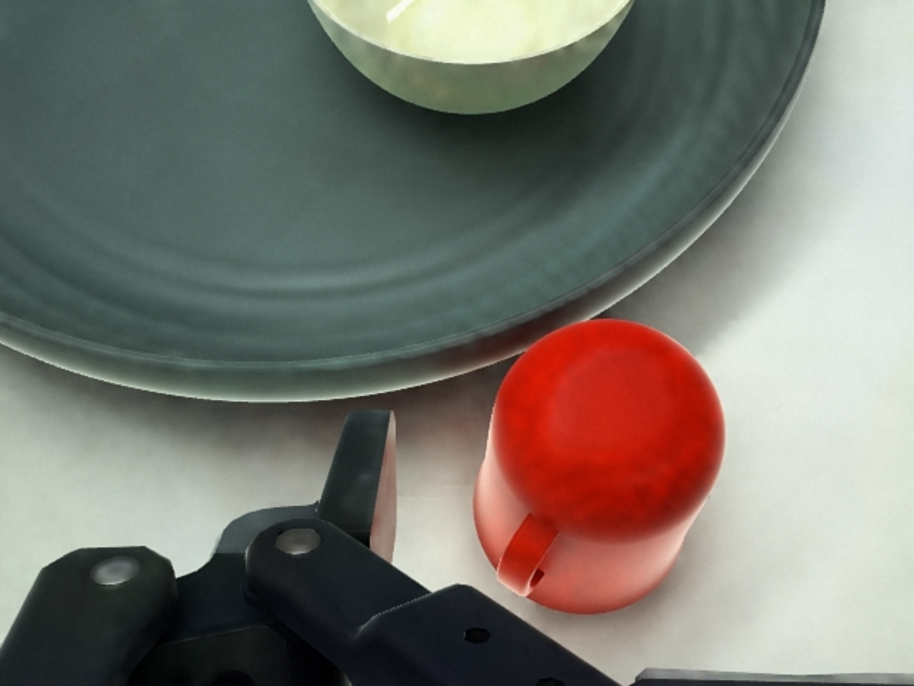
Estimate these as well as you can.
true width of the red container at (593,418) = 1.5 inches
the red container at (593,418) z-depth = 6.6 inches
